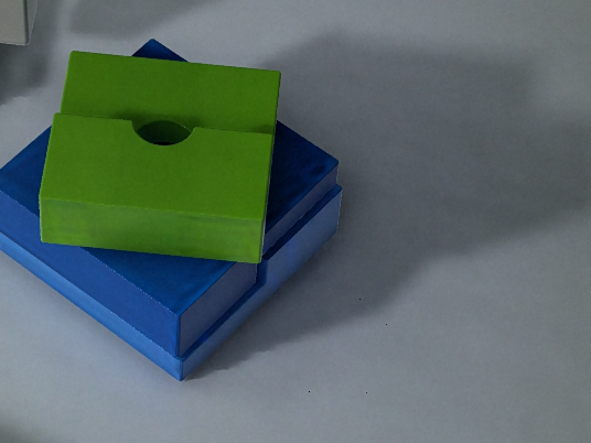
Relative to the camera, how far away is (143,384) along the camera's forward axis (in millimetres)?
655

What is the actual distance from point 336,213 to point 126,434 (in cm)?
9.0

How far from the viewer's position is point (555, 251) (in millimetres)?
691

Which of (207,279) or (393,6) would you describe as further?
(393,6)

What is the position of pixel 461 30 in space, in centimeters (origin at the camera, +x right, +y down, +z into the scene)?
(5.1, -5.9, 73.9)

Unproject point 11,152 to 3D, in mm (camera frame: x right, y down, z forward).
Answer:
(-83, -20, 701)

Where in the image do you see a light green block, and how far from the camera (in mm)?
(138, 209), 629 mm

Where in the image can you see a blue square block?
(203, 293)

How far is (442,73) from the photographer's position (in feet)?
2.390

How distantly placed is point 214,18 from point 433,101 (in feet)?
0.240

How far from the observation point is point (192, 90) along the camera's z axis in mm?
666

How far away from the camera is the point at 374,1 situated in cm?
74.4

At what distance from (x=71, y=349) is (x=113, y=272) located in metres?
0.032

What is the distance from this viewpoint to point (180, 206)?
2.063 ft

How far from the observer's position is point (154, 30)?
2.402 feet

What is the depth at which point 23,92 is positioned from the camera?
0.715 metres

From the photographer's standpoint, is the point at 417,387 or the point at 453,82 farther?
the point at 453,82

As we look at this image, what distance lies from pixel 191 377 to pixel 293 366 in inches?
1.12

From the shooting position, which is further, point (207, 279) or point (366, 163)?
point (366, 163)
